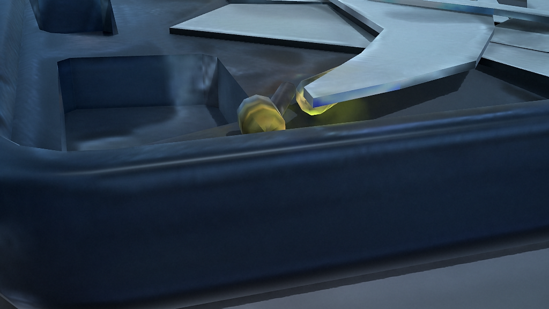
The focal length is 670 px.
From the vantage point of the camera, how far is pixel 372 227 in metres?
0.185

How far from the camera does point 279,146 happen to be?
0.168 metres

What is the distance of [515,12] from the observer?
0.940 ft

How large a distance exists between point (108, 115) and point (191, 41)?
49 mm

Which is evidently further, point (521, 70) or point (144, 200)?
point (521, 70)

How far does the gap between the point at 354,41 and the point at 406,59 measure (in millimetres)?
58

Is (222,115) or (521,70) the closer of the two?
(521,70)

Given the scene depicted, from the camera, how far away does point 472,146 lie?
0.183 metres

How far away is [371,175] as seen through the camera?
17.7cm

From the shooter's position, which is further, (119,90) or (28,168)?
(119,90)

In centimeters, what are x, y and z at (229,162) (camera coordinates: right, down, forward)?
(-1.1, 0.2, 16.3)

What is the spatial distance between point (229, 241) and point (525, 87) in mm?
128

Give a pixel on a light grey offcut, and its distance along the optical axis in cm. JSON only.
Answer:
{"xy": [253, 21], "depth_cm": 30.6}

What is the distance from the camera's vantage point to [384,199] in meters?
0.182

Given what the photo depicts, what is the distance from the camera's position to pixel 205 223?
168 millimetres

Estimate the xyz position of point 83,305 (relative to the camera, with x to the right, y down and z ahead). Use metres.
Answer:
(-0.049, 0.038, 0.170)

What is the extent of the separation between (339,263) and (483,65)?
10.9cm

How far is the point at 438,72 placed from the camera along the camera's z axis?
21.1cm
